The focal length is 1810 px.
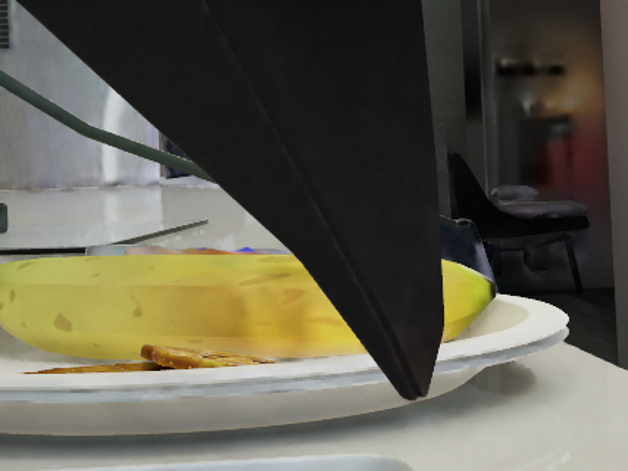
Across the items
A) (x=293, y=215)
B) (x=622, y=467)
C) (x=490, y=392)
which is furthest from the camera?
(x=490, y=392)

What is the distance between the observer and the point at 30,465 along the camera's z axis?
1.359ft

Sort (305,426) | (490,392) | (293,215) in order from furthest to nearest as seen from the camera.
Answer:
1. (490,392)
2. (305,426)
3. (293,215)

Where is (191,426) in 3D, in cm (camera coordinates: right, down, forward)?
(-3.0, 4.7, 44.3)

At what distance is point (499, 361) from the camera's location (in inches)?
17.94

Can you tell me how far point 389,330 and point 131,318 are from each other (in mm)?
348

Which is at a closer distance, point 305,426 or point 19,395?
point 19,395

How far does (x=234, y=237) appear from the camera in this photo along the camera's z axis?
125.8cm

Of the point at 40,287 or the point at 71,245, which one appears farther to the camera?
the point at 71,245

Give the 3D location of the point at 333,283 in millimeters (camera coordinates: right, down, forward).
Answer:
(2, 5, 200)

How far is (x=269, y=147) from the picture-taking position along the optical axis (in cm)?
18.4

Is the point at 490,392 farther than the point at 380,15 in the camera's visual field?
Yes

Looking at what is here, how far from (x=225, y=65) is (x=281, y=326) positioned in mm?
361

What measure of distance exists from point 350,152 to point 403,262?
1.8cm

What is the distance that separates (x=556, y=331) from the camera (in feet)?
1.599

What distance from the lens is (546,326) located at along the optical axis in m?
0.485

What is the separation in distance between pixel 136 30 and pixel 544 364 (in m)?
0.393

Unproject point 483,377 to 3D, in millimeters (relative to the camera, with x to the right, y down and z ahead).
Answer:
(50, 42, 530)

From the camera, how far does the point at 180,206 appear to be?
1.808 m

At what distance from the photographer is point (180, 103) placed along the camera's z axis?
0.597 feet

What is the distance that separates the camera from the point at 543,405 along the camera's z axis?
0.474 meters

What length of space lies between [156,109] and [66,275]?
1.262ft

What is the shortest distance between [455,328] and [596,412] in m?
0.099
